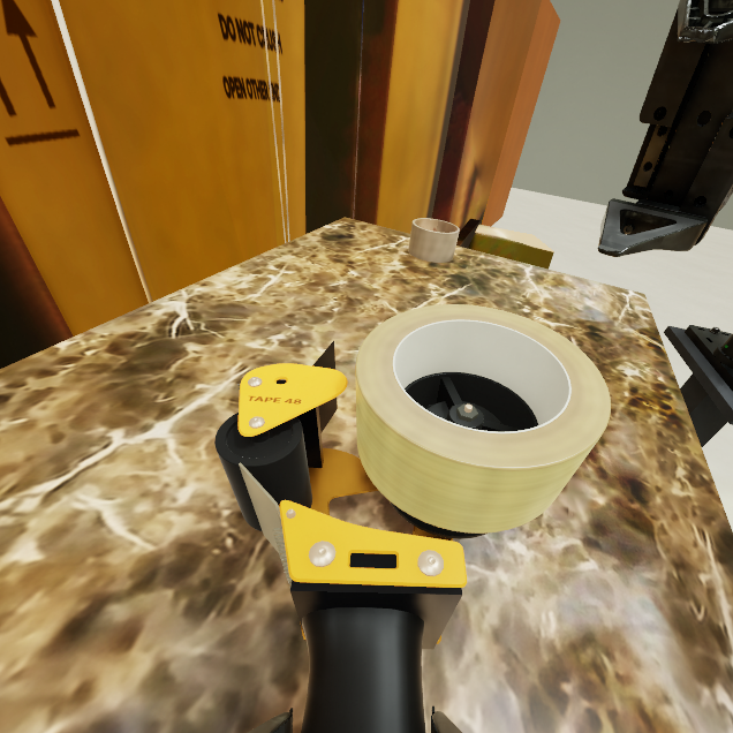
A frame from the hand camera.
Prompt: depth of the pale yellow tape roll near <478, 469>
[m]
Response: 0.118 m

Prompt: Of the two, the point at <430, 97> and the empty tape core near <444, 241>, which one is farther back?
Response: the point at <430, 97>

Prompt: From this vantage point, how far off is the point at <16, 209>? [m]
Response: 0.547 m

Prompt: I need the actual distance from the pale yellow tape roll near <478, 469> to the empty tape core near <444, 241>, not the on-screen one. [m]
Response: 0.595 m

